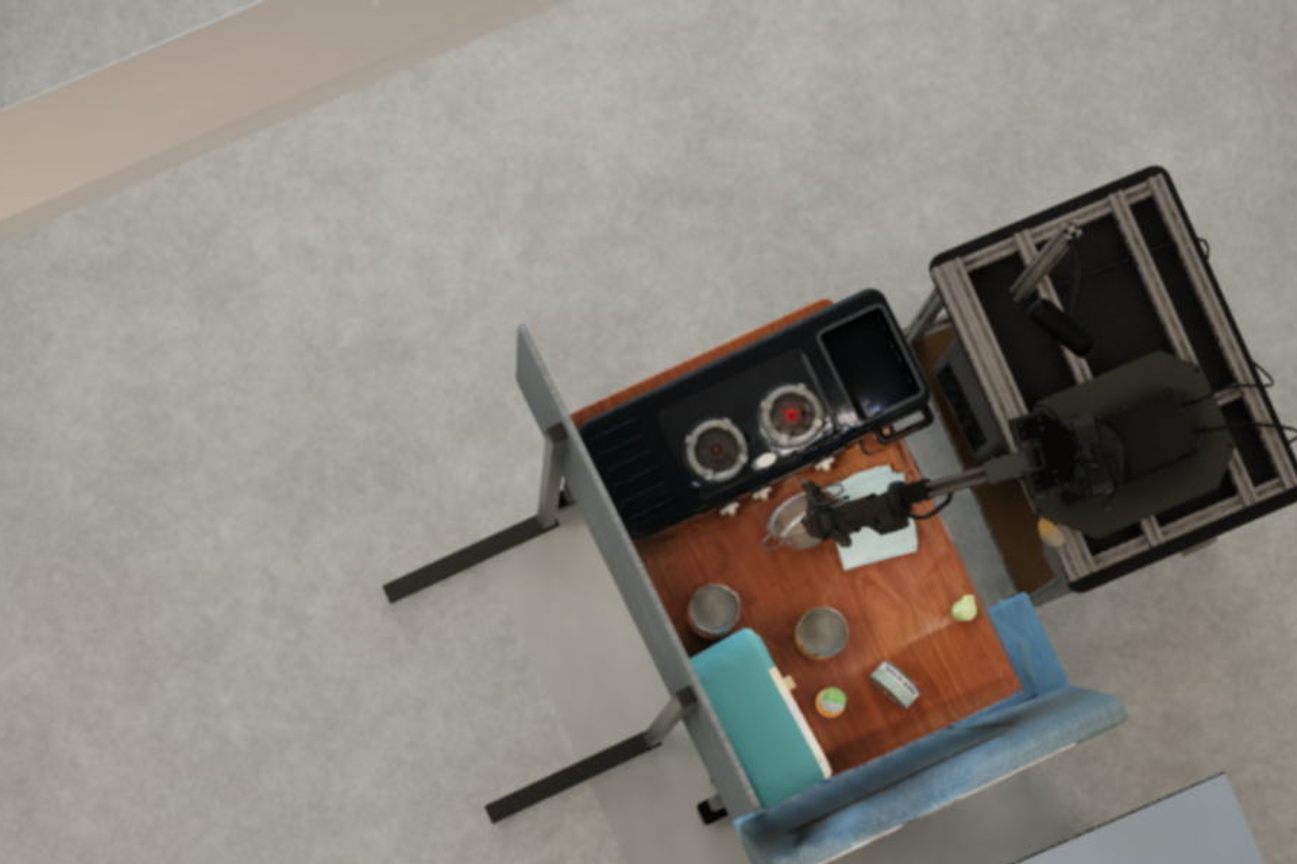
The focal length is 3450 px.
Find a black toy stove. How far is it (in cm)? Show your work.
Location: (789, 426)
Edge pixels: (727, 354), (785, 477)
Apparent size = √((785 - 727)² + (477 - 354)²) = 136 px
Actual size ≈ 18.1 cm
Depth = focal length · actual size / apparent size = 3450 · 18.1 / 136 = 459.2 cm
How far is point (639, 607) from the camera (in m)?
4.53
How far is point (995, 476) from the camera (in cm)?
426.4
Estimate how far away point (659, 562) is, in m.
4.61
